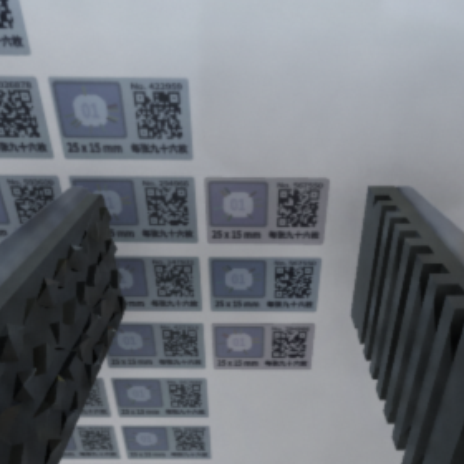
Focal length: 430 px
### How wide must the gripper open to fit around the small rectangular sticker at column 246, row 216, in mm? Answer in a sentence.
Side to side, the width of the small rectangular sticker at column 246, row 216 is about 14 mm.

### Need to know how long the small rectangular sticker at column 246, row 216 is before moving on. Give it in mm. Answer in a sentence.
From one end to the other, the small rectangular sticker at column 246, row 216 is roughly 25 mm.

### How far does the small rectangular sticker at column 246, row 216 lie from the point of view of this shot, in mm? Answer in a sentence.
The camera sees the small rectangular sticker at column 246, row 216 at a depth of 90 mm.

